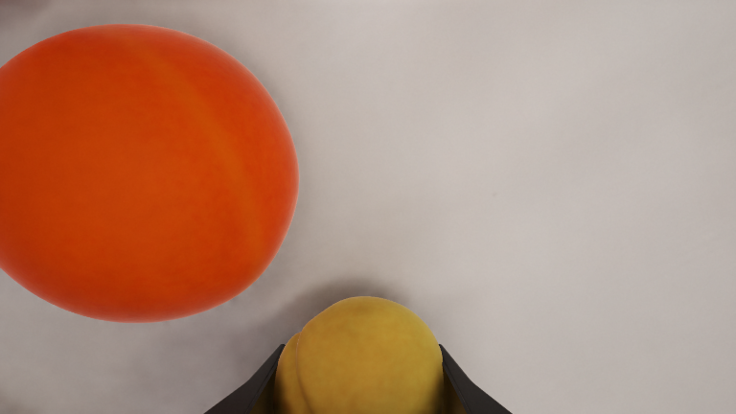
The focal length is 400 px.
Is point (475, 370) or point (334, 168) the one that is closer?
point (334, 168)

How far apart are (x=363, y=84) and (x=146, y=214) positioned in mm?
85

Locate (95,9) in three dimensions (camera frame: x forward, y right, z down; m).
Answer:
(0.128, -0.086, -0.063)

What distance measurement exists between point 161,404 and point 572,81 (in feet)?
0.76

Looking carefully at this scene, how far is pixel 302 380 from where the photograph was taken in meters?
0.12

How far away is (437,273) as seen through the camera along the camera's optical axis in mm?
169

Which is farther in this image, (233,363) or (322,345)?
(233,363)

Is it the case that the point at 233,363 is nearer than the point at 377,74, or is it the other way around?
the point at 377,74

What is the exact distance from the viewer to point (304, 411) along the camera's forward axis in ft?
0.40

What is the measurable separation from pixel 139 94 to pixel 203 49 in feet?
0.08

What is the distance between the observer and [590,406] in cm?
20.2

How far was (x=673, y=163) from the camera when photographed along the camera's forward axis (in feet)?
0.49

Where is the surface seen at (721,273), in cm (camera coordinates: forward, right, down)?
(16.9, 14.8, 2.8)

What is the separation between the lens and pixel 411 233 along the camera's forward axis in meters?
0.16

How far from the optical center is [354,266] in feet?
0.55

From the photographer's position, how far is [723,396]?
0.20 meters

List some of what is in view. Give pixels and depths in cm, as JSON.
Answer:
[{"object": "orange round fruit", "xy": [112, 140], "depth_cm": 7.4}]

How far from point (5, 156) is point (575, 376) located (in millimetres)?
223
